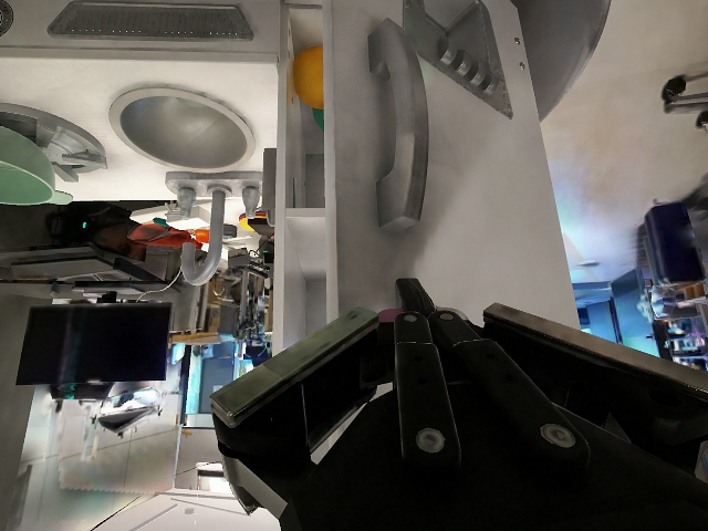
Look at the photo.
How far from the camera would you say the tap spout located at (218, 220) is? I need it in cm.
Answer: 53.2cm
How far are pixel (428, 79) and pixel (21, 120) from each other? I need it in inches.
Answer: 17.6in
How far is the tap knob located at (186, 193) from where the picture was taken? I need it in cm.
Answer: 53.5cm
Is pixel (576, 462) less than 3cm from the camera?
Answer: No
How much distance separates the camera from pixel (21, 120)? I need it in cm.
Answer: 38.9cm
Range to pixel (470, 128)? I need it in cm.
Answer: 26.3cm
